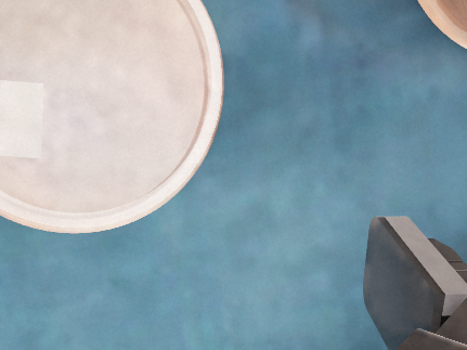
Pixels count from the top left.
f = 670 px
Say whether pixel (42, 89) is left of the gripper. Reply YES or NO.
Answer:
YES
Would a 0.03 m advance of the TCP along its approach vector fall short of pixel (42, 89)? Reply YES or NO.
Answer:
YES
